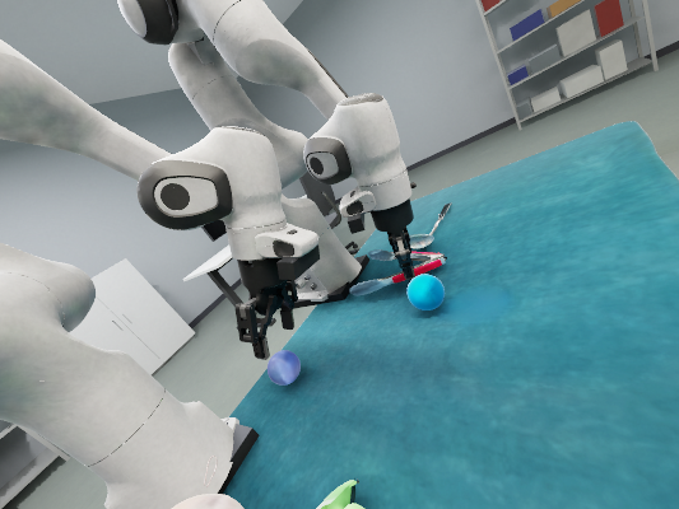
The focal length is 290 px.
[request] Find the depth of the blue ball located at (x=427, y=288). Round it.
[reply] 0.47 m
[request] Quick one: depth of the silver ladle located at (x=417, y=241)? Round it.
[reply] 0.68 m
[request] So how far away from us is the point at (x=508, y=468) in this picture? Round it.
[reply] 0.26 m
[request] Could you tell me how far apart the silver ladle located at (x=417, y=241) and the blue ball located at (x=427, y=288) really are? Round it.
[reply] 0.23 m
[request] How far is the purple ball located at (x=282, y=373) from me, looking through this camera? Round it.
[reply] 0.52 m
